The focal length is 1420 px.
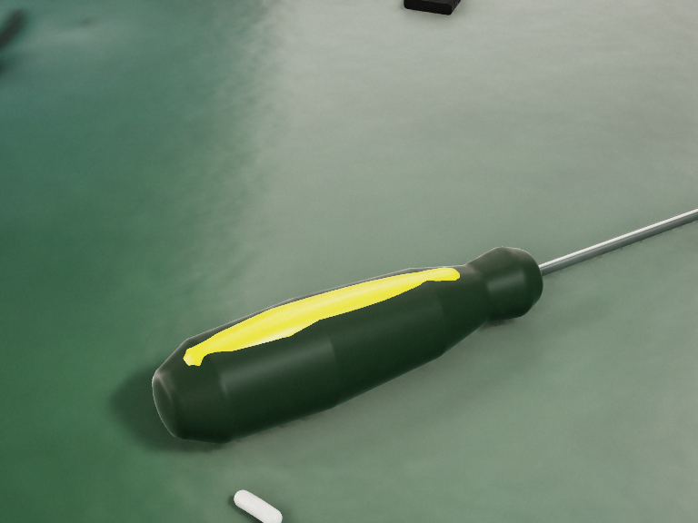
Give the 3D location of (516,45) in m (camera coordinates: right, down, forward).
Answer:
(0.051, -0.065, 0.429)

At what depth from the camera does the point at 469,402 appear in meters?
0.307

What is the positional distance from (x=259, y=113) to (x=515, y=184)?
8.0 centimetres

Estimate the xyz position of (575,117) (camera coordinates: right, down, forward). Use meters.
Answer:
(0.063, -0.040, 0.395)

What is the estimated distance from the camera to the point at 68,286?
1.135ft

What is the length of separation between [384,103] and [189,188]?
6.6 centimetres

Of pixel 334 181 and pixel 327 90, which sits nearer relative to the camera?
pixel 334 181

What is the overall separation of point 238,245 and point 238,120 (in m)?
0.060

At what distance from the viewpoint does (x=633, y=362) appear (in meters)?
0.314

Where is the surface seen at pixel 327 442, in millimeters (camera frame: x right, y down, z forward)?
(-5, 38, 299)

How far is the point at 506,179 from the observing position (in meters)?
0.373

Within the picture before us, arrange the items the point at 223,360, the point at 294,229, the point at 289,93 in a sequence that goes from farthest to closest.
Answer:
1. the point at 289,93
2. the point at 294,229
3. the point at 223,360

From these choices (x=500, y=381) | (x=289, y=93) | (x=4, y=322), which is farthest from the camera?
(x=289, y=93)

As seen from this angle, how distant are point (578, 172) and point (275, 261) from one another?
0.086 metres

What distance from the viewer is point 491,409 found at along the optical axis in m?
0.305

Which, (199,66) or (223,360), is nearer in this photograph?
(223,360)

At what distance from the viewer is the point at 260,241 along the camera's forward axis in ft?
1.170

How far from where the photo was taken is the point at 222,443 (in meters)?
0.290

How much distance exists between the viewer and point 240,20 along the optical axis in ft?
1.478

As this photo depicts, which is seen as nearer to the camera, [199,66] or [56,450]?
[56,450]

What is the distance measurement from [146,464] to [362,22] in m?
0.195

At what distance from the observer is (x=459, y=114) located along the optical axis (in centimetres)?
40.0

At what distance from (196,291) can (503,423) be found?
0.280 ft
